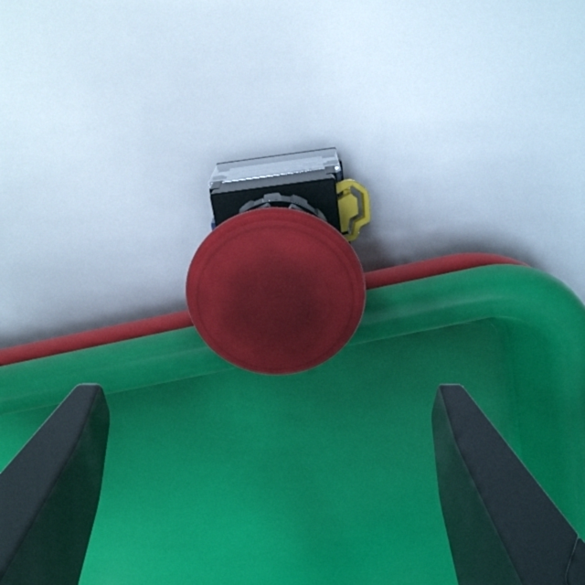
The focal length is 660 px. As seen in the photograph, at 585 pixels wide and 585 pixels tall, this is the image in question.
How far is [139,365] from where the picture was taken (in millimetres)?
173

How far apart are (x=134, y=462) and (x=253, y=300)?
4.15 inches

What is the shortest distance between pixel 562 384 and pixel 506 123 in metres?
0.077

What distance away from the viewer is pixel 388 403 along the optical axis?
205 mm

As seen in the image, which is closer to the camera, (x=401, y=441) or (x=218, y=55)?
(x=218, y=55)

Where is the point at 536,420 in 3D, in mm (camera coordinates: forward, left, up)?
(193, -71, -37)

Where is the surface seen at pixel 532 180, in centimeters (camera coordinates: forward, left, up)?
(20.2, -7.3, 3.4)

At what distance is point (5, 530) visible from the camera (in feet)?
0.299

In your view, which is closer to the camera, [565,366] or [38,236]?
[565,366]

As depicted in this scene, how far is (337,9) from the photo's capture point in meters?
0.183

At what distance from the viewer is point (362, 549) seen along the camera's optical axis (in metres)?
0.230

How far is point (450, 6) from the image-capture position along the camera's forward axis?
0.182 m

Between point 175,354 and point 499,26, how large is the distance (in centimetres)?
12.7

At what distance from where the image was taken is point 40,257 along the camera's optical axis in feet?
0.699

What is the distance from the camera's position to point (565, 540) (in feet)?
0.294

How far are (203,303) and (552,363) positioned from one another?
9.8 centimetres

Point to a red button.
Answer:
[259, 275]
